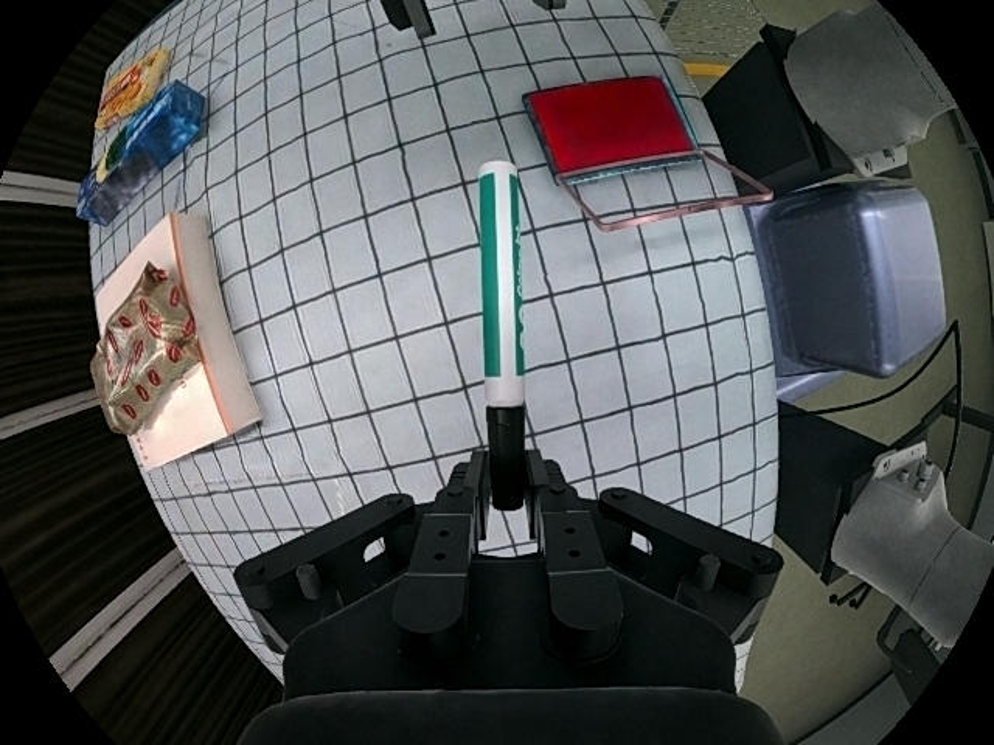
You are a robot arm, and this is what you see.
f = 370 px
How far does the blue box at pixel [154, 145] sit to either side of the jaws (metres)?
Left: 0.343 metres
Quick check: fingertips to the blue box at pixel [154, 145], along the approach axis, how far (metres)?
0.084 metres
In the wrist camera image, does the gripper need to move up or down to point straight at the blue box at pixel [154, 145]?
Up
How far ahead of the fingertips, along the gripper's axis, is the foil bag at pixel [137, 371] (metres)?
0.046 metres
sideways + vertical offset from gripper axis to the foil bag at pixel [137, 371]
In metres, please.
Left: 0.290 metres, then up: 0.037 metres
